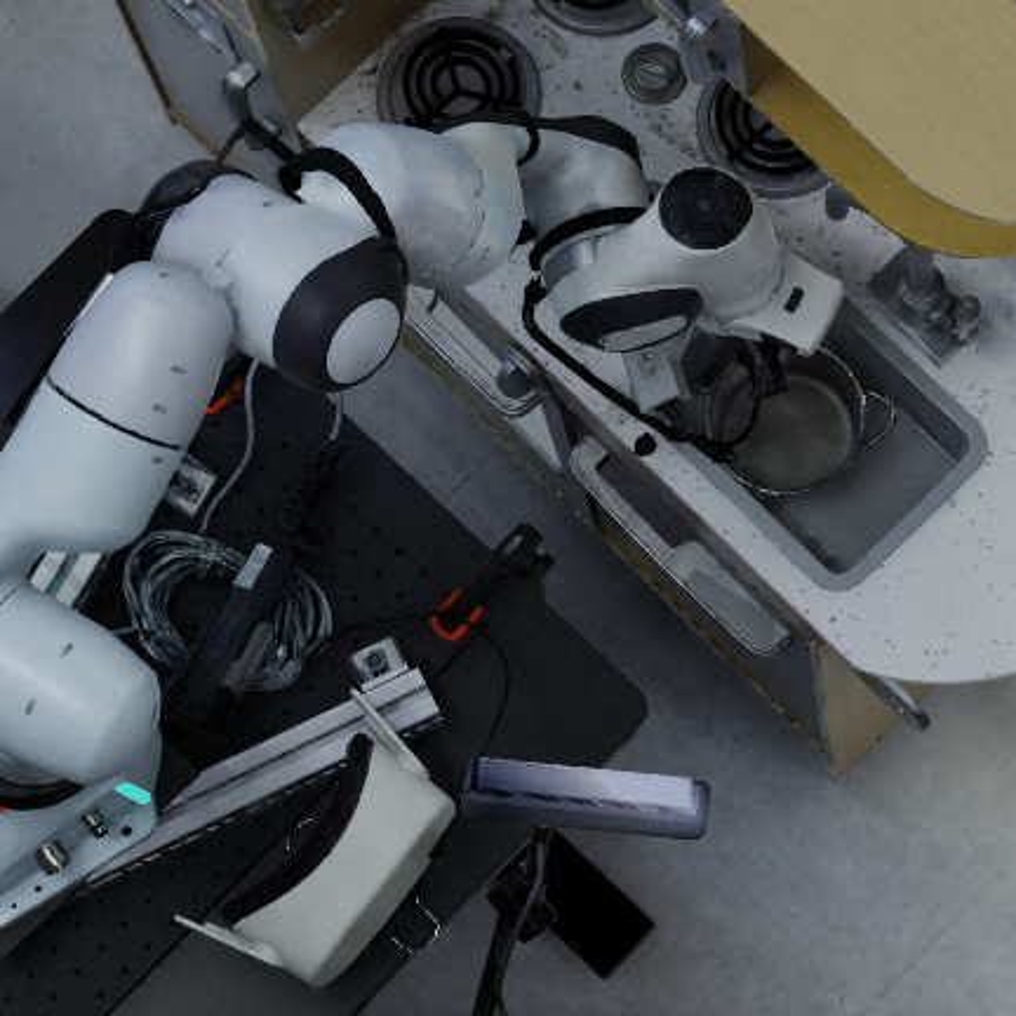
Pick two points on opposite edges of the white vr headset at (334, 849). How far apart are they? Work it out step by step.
Physical span ≈ 19.2 cm
Edges: (252, 956), (411, 750)
Apparent span = √((411 − 252)² + (956 − 750)²) = 260 px
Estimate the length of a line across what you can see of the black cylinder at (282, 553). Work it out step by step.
Physical span ≈ 25.4 cm
Edges: (188, 730), (341, 444)
Apparent span = √((341 − 188)² + (730 − 444)²) = 324 px
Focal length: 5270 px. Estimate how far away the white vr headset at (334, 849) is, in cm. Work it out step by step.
Distance = focal length × physical span / apparent span = 5270 × 19.2 / 260 = 389.2 cm
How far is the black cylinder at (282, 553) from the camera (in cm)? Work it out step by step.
Distance = focal length × physical span / apparent span = 5270 × 25.4 / 324 = 413.1 cm
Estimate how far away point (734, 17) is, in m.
3.923
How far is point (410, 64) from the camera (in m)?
4.328
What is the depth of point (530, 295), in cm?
407.7
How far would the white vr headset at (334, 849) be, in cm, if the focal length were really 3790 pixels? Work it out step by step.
Distance = focal length × physical span / apparent span = 3790 × 19.2 / 260 = 279.9 cm
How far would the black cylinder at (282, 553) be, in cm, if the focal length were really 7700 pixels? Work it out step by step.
Distance = focal length × physical span / apparent span = 7700 × 25.4 / 324 = 603.6 cm
